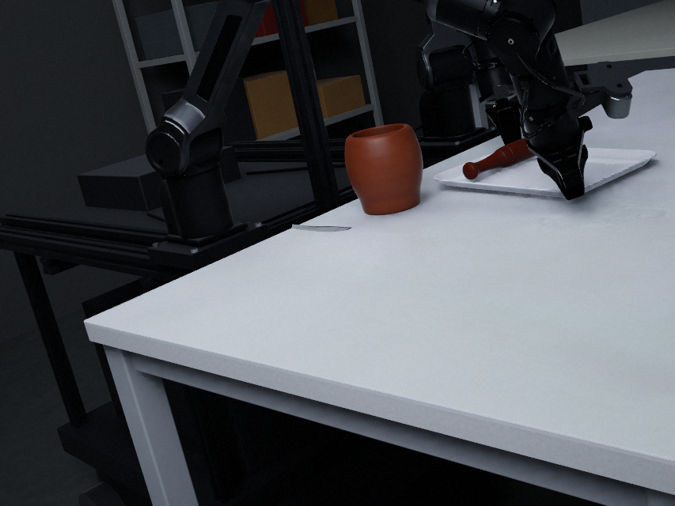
The terracotta-orange mortar @ column 392, row 164 appears at a camera distance of one thousand seventy-four millimetres.
Measured from the camera, the reddish-brown pestle @ column 506, row 152 is one thousand one hundred seventy-four millimetres away.
Between the spot at pixel column 396, row 192 and the spot at pixel column 494, row 451, the more distant from the lens is the spot at pixel column 396, row 192.
Of the spot at pixel column 312, row 296 and the spot at pixel column 199, row 471, nearest the camera position is the spot at pixel column 312, row 296.
The distance from the camera to the spot at pixel column 444, row 26 exceeds that to the spot at pixel column 540, row 295 by seven hundred fourteen millimetres.
The distance from the camera to the spot at pixel column 465, row 173 is one thousand one hundred fifty-two millimetres.
